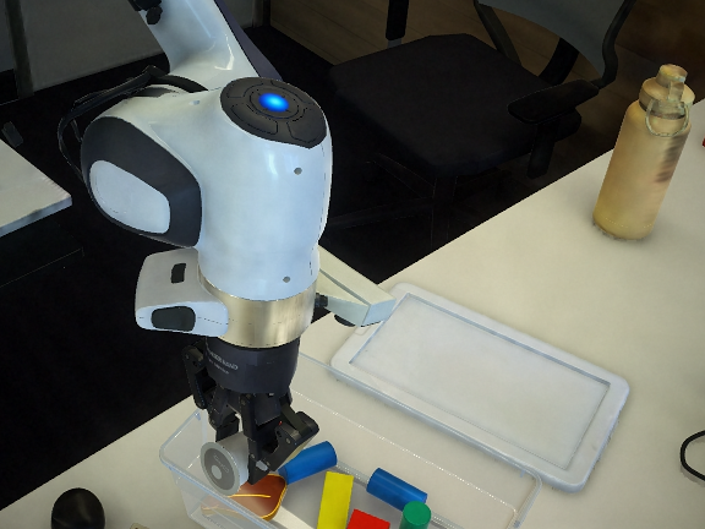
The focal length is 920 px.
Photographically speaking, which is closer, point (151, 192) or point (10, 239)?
point (151, 192)

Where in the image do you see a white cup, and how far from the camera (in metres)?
(216,456), 0.777 metres

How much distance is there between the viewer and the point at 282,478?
999 millimetres

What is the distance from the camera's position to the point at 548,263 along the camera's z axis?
1345mm

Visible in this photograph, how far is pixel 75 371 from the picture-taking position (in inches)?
82.46

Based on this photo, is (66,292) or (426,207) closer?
(66,292)

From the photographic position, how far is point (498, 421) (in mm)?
1099

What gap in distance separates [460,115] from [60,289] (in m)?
1.072

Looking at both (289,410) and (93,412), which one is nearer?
(289,410)

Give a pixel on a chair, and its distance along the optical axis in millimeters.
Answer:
[436,119], 2101 millimeters

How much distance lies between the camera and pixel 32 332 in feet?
7.136

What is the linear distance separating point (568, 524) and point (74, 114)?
27.26 inches

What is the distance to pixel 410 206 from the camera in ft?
8.044

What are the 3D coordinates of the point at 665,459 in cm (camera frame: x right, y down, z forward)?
(36.6, 22.8, 108.7)

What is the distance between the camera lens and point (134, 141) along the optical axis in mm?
603

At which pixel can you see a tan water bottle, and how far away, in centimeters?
(645, 157), 130.8 centimeters

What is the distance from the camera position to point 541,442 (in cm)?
108.0

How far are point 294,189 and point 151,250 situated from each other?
6.307 feet

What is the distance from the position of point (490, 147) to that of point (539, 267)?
2.484 ft

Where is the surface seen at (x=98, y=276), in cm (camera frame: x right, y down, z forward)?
(-64.8, 3.0, 234.5)
